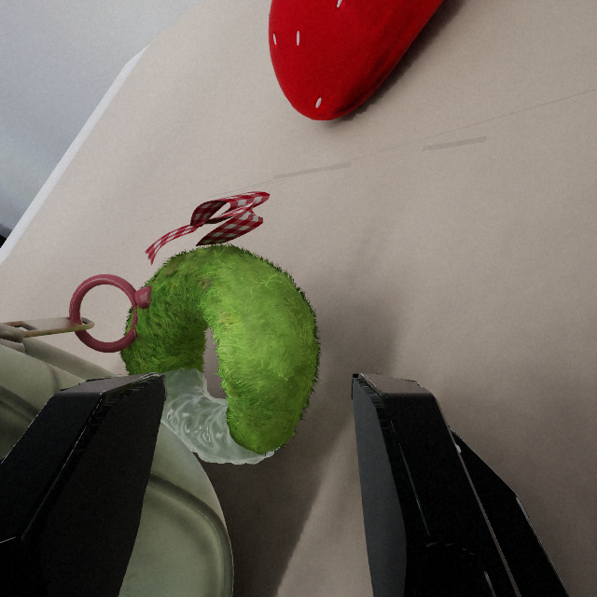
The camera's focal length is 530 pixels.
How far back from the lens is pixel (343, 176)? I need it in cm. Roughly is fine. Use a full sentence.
Pixel (343, 176) appears at a camera distance of 21 centimeters.
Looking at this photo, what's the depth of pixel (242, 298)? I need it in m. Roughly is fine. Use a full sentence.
Pixel (242, 298) is at a depth of 0.12 meters.
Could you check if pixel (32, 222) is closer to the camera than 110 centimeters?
Yep.
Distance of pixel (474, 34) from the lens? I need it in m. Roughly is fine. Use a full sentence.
Pixel (474, 34) is at a depth of 0.20 meters.
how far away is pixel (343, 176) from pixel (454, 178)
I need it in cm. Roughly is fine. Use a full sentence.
The vector from pixel (454, 178) to pixel (343, 176) has a length of 6 centimeters.
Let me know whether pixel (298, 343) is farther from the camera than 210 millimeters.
Nope.
